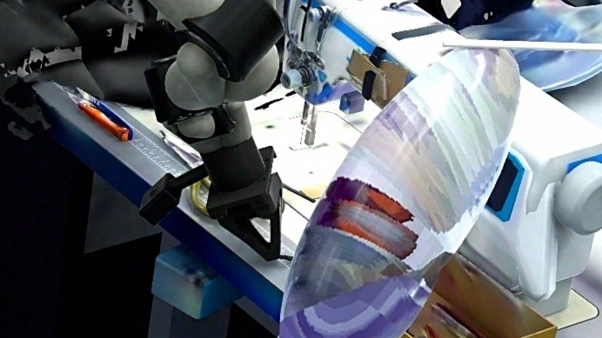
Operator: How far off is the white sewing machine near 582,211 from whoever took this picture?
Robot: Estimated at 2.84 meters.
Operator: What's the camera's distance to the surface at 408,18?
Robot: About 3.05 meters.
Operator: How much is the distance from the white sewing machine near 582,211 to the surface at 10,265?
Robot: Best guess: 1.00 meters.
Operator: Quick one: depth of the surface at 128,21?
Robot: About 3.34 meters.
